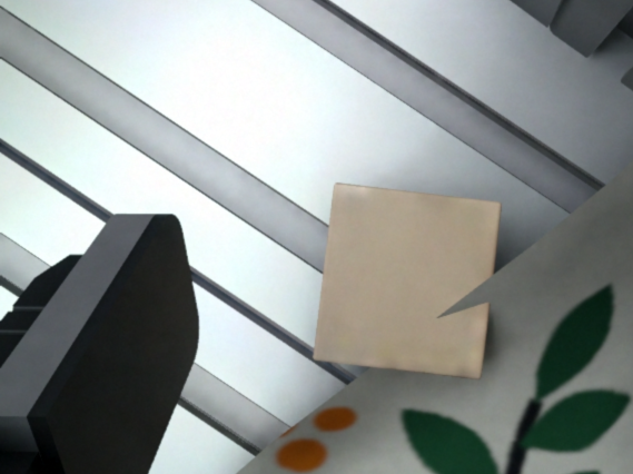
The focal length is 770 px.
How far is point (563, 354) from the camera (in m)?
0.145
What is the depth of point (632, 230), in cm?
13.0
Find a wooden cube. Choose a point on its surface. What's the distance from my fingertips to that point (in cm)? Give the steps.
Where the fingertips would meet: at (421, 282), depth: about 9.9 cm
Wooden cube: at (392, 262), depth: about 13.1 cm
Forward = object depth - fingertip depth = 13.1 - 9.9 = 3.2 cm
Right of the fingertips: about -0.5 cm
Down from the fingertips: about -0.2 cm
Total distance = sqrt(forward^2 + right^2 + down^2) = sqrt(3.2^2 + (-0.5)^2 + (-0.2)^2) = 3.2 cm
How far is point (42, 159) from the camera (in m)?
0.162
